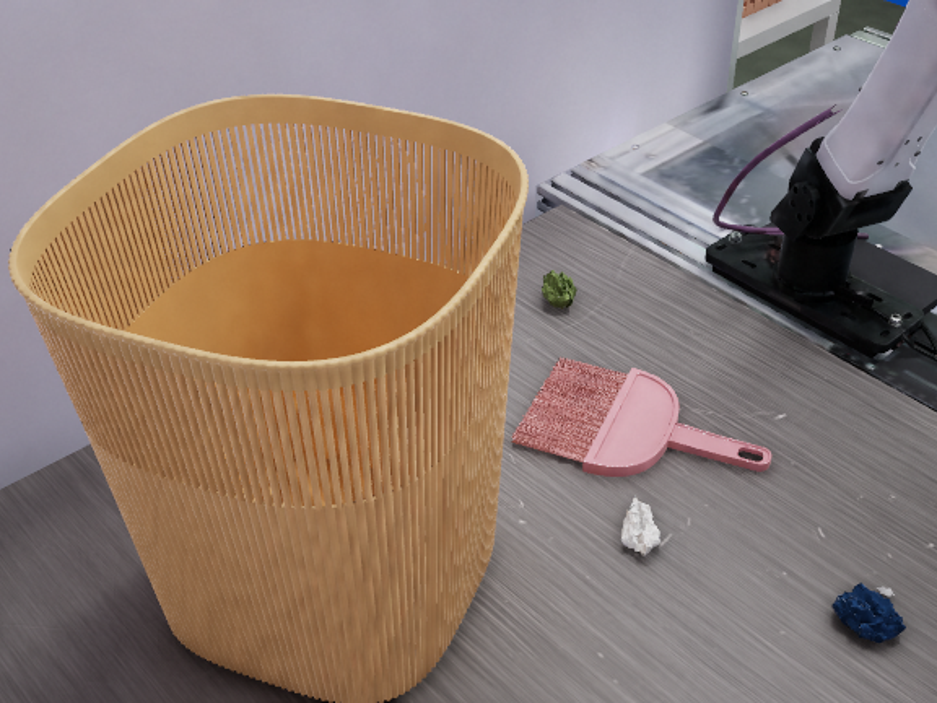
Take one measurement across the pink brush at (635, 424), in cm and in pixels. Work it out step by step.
True span ≈ 17.2 cm
Edges: (529, 408), (743, 441)
Span in pixels = sqrt((743 - 529)^2 + (441 - 408)^2) = 217 px
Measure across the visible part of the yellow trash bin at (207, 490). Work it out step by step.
True span ≈ 36.6 cm
Edges: (225, 668), (280, 94)
Span in pixels = sqrt((280 - 225)^2 + (668 - 94)^2) = 577 px
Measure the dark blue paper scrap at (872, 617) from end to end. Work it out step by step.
True span ≈ 4.1 cm
Edges: (847, 592), (892, 637)
Span in pixels = sqrt((892 - 847)^2 + (637 - 592)^2) = 64 px
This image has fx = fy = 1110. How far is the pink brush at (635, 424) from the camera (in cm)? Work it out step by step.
Distance from the camera = focal length * true span / span in pixels = 1110 * 17.2 / 217 = 88.0 cm
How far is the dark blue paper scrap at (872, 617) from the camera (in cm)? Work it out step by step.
Distance from the camera = focal length * true span / span in pixels = 1110 * 4.1 / 64 = 71.1 cm
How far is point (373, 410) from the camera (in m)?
0.528
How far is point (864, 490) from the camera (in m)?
0.844
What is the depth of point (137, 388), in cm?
53.9
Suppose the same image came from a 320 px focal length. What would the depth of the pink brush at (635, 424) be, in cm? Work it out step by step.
Distance from the camera = focal length * true span / span in pixels = 320 * 17.2 / 217 = 25.4 cm
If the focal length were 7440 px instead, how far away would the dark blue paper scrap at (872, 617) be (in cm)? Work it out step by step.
Distance from the camera = focal length * true span / span in pixels = 7440 * 4.1 / 64 = 476.6 cm
